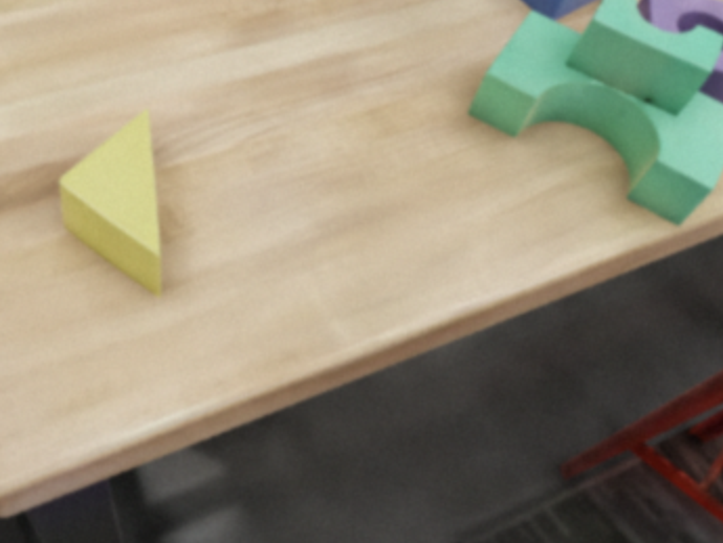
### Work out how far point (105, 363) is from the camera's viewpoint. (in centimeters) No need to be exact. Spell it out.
Forty centimetres

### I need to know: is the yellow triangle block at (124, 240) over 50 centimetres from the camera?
No

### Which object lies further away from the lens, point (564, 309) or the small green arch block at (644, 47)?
Point (564, 309)

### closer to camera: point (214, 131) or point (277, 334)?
Point (277, 334)

